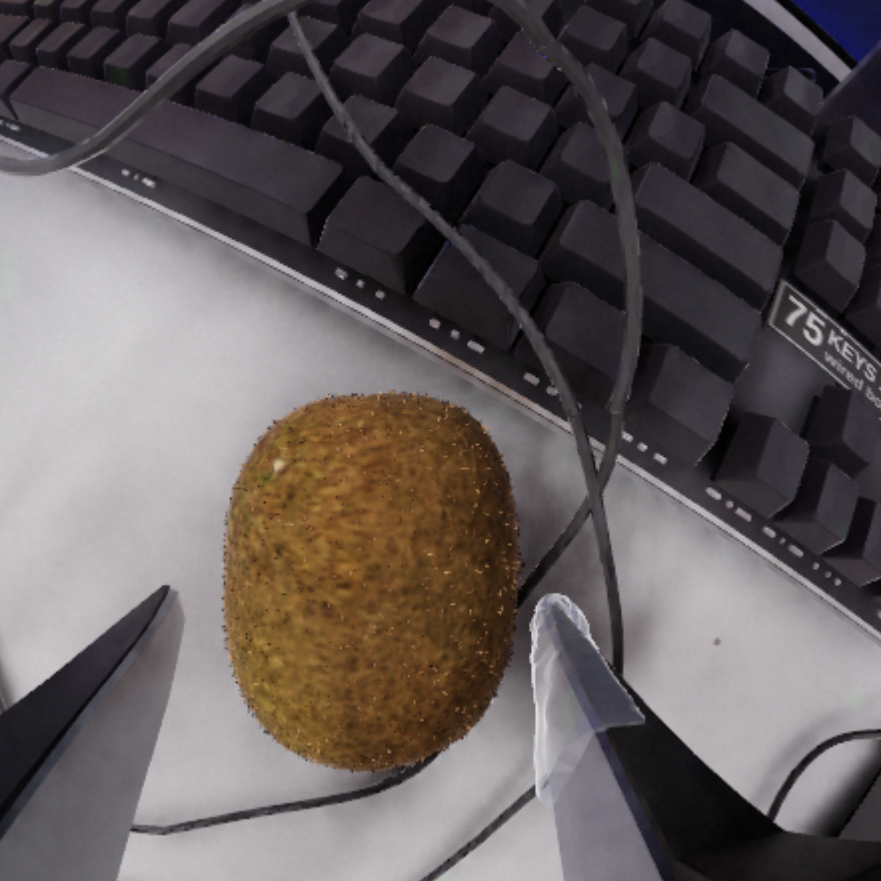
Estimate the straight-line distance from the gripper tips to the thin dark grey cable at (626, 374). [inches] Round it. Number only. 3
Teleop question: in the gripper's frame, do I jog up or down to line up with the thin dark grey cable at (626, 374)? up
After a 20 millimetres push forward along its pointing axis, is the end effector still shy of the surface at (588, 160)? yes
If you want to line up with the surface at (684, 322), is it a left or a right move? right
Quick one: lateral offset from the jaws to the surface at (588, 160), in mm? 48 to the right
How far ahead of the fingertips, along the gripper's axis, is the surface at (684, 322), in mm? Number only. 26
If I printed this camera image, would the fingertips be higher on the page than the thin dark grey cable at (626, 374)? no
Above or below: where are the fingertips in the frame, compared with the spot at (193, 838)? above
